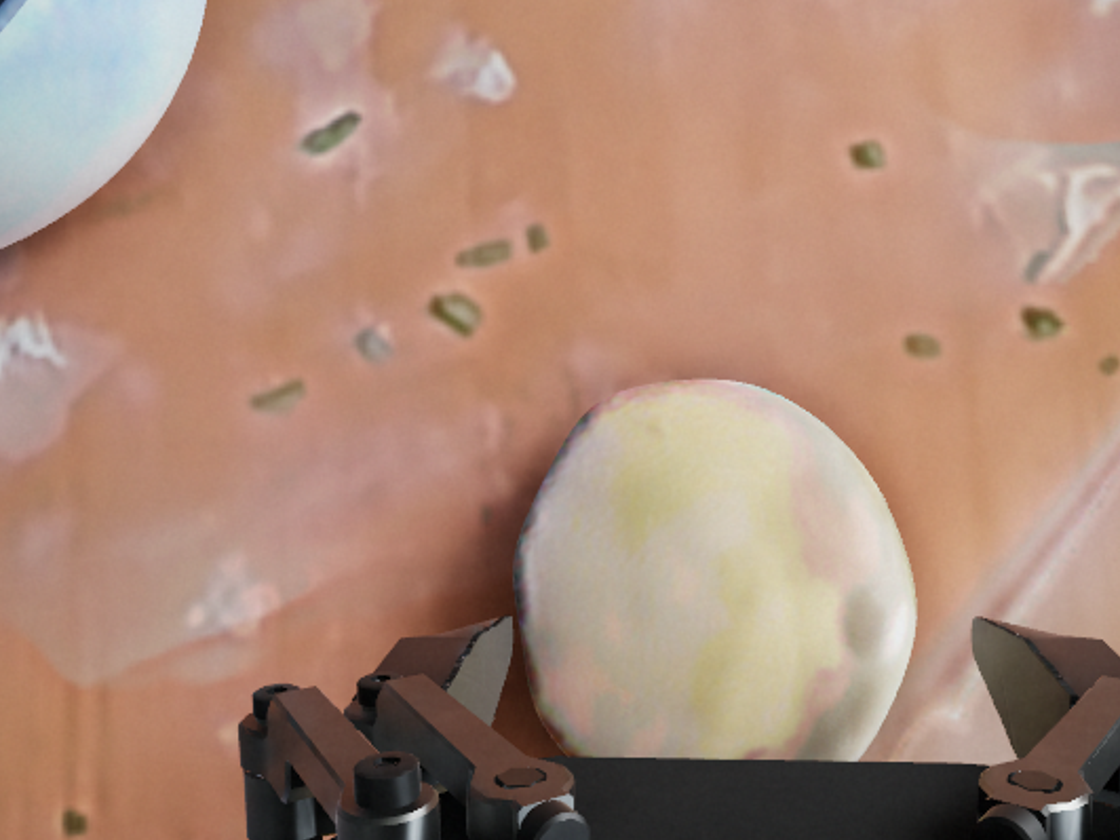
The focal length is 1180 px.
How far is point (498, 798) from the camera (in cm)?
11.6
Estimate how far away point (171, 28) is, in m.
0.24
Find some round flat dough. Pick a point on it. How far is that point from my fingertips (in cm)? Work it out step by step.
Where the fingertips would meet: pixel (739, 623), depth ≈ 23.2 cm
Round flat dough: pixel (684, 530), depth ≈ 23.6 cm
Ahead = object depth − fingertip depth = 23.6 − 23.2 = 0.4 cm
Right of the fingertips ≈ -1.1 cm
Down from the fingertips ≈ -1.8 cm
Straight-line distance = √(ahead² + right² + down²) = √(0.4² + (-1.1)² + (-1.8)²) = 2.1 cm
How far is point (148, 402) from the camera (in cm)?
27.0
